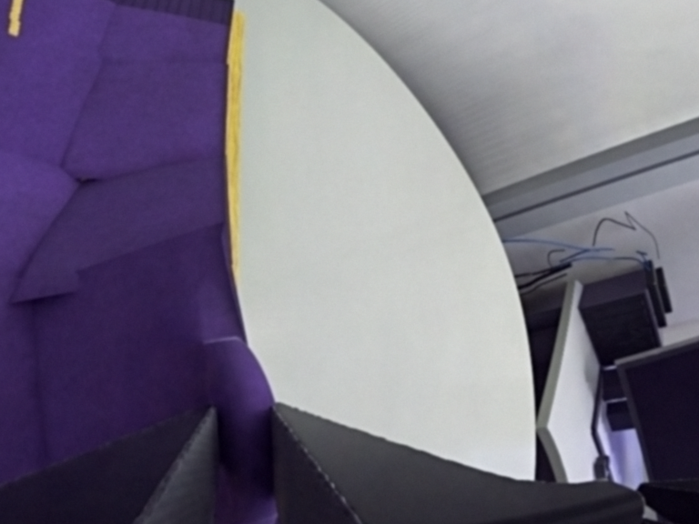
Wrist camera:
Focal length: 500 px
(1) Please tell me the depth of the point at (x=86, y=448) as seen from the camera. Roughly is fine. Say it as you would aloud.
Solution: five inches
(2) What is the distance between the camera and the point at (x=236, y=137)? Roughly is fine. Say it as you would aloud.
Solution: twelve inches
(3) Between the point at (x=423, y=456) and the point at (x=449, y=124), which is further from where the shot was taken?
Solution: the point at (x=449, y=124)
(4) I'd like the distance from the camera to the point at (x=173, y=228). Roughly is fine. Say it as you would aloud.
Solution: seven inches
